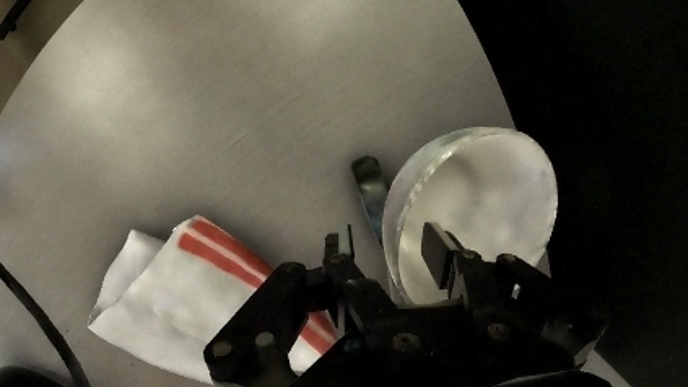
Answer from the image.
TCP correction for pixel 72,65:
Left: 8.6in, then up: 4.7in.
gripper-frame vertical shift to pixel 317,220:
Down: 0.6in.
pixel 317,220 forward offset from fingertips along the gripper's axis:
2.2in.
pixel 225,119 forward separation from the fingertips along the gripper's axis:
1.8in.
